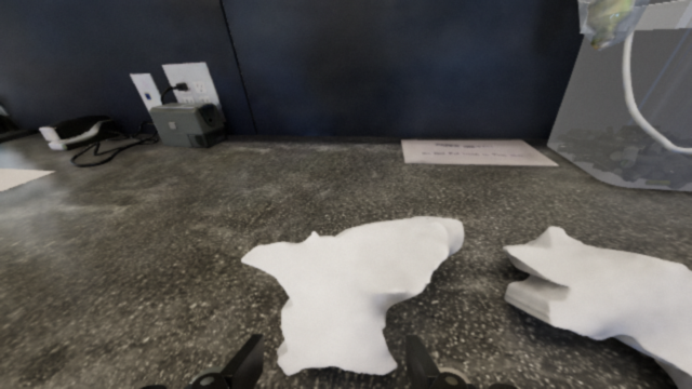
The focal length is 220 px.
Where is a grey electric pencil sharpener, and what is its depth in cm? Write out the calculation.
Location: (197, 134)
Edge pixels: (188, 102), (188, 148)
Size in the image = 148 - 102 = 46 px
True size ≈ 11.4 cm
Distance from the camera = focal length * true size / size in the image = 220 * 11.4 / 46 = 54.5 cm
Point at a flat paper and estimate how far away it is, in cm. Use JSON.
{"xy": [493, 155], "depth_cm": 45.1}
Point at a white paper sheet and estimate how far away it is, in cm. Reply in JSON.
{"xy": [7, 180], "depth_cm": 46.9}
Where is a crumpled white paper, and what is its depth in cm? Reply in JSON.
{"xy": [324, 291], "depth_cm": 14.4}
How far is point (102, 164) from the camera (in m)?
0.52
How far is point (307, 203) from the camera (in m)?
0.34
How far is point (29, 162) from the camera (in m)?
0.56
